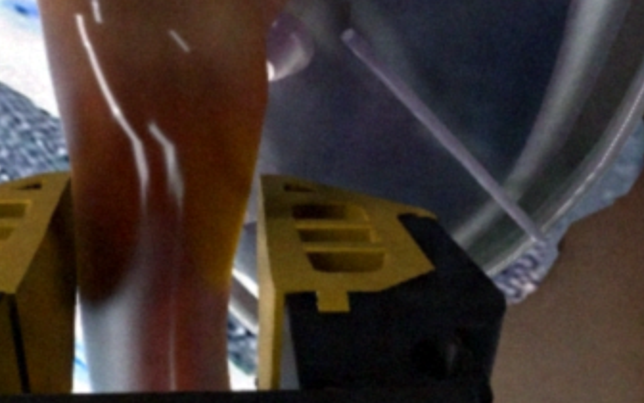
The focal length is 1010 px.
So is the surface at [161, 348] further from the camera than 0.094 m, would you say? Write 1 for yes and 0 for no. Answer: 1
What distance is the surface at [35, 275] from the camera at, in m? Digits only. Answer: 0.128
Given the surface at [528, 100] and the surface at [83, 39], return the one closer to the camera. Answer: surface at [83, 39]
So how far away from us is the surface at [635, 359] in this picture, in m? Digits only. Answer: 0.396
Find the distance between the surface at [309, 127] and the camera. In m, please. Digits only. Answer: 0.202
At what distance from the camera does the surface at [171, 6] appear, in m? Digits only. Answer: 0.110
